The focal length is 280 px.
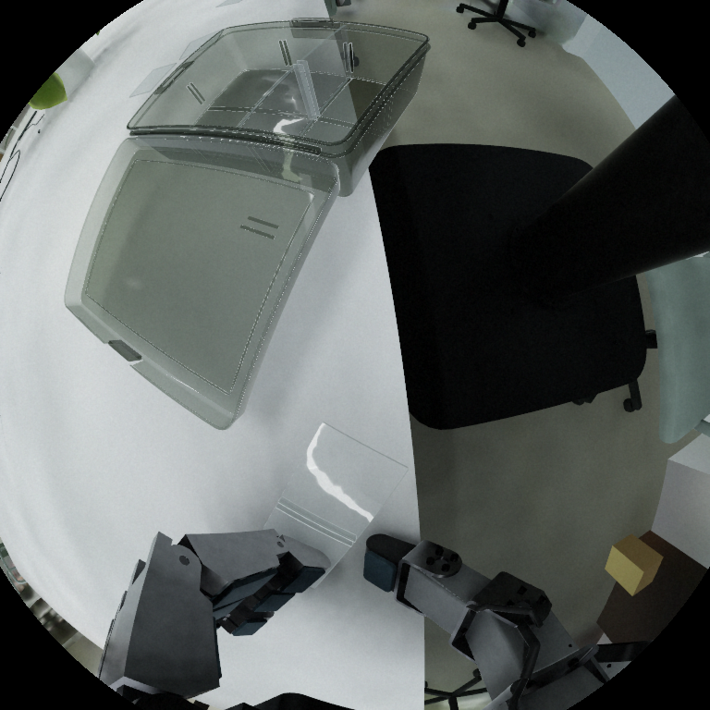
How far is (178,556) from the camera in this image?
6.3cm

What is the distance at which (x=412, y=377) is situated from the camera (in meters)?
0.47

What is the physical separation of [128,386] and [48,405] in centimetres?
15.0

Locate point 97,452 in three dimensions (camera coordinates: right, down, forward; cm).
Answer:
(-20.5, 7.8, 15.1)

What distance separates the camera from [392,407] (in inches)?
5.33

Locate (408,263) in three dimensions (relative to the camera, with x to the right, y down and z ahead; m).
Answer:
(0.092, -0.159, 0.469)

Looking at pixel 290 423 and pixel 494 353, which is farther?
pixel 494 353

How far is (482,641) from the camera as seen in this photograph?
6.4cm

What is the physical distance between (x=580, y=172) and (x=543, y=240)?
1.239 ft

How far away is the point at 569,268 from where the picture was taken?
32.5cm

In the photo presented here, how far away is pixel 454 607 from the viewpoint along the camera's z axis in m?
0.08

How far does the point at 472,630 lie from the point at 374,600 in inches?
3.29

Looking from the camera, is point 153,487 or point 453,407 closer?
point 153,487

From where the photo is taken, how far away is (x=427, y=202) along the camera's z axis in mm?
466

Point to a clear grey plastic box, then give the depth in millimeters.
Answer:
(173, 233), 117 millimeters

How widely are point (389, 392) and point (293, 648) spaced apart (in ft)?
0.77

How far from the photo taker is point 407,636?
134mm

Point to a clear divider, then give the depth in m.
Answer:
(345,492), 0.131 m
